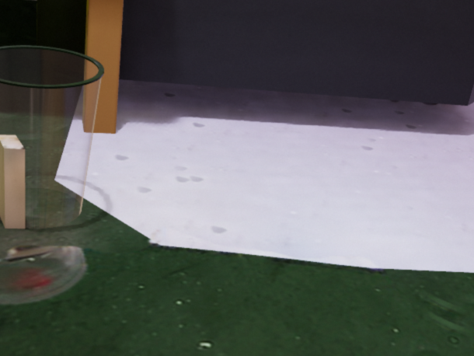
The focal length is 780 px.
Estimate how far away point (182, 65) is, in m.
0.916
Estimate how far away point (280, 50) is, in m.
0.927
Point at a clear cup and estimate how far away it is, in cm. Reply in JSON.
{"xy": [33, 109], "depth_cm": 60.4}
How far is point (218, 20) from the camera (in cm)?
89.7
